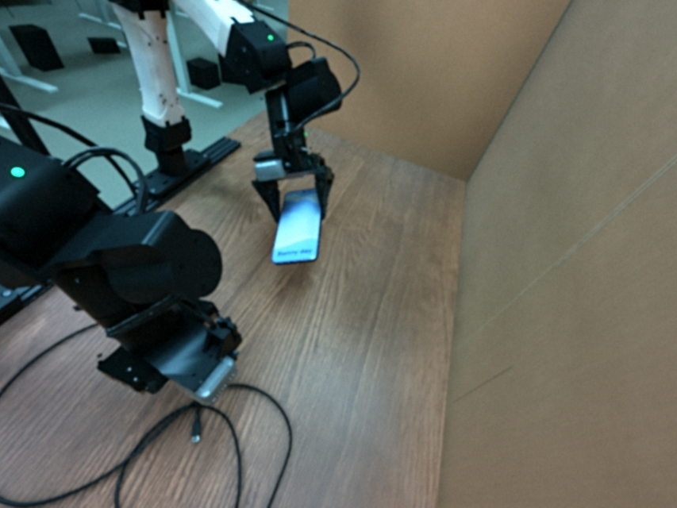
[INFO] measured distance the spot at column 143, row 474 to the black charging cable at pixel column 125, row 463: 2.7 centimeters.
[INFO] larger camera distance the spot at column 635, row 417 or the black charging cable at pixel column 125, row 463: The black charging cable at pixel column 125, row 463.
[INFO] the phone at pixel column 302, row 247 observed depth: 46.3 centimeters.
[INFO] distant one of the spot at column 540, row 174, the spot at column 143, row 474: The spot at column 540, row 174.
